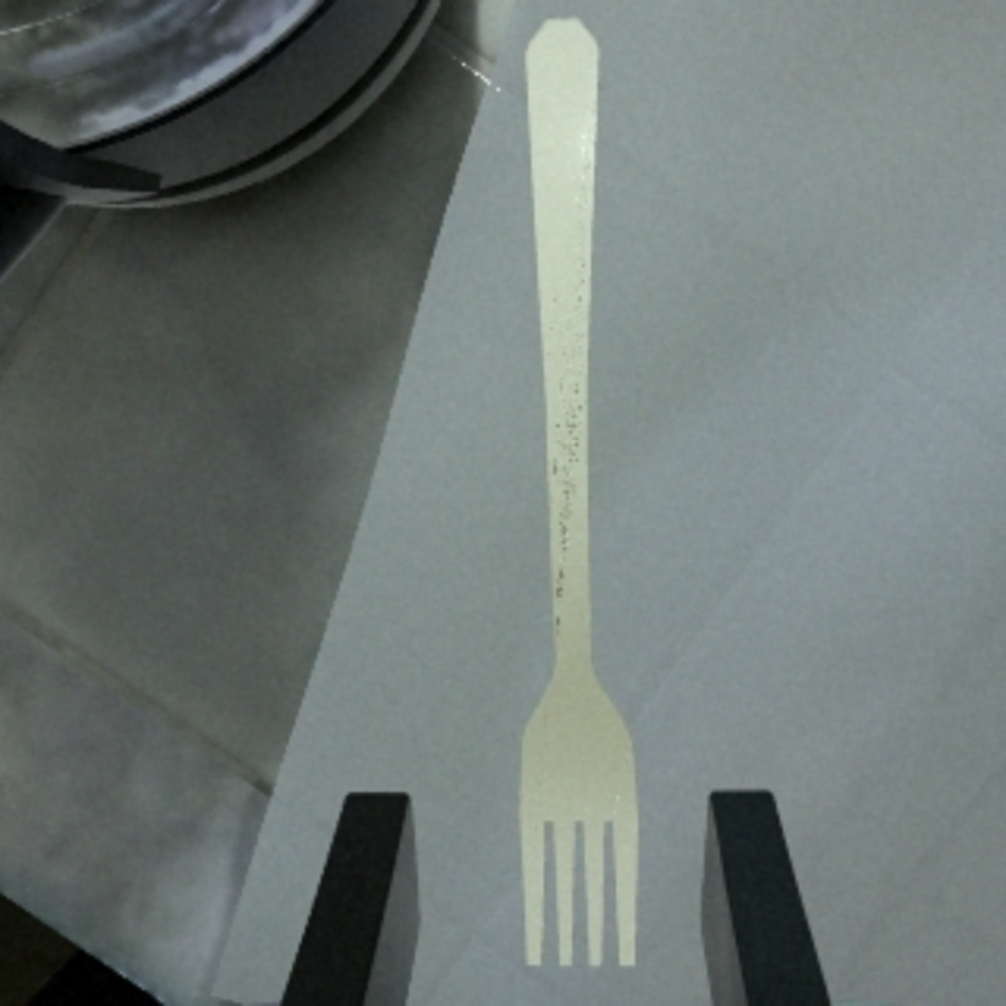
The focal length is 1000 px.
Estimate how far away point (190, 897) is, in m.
0.217
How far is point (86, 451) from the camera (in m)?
0.214
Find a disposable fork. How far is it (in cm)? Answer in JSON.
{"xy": [583, 787], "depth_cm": 21.1}
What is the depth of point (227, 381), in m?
0.213
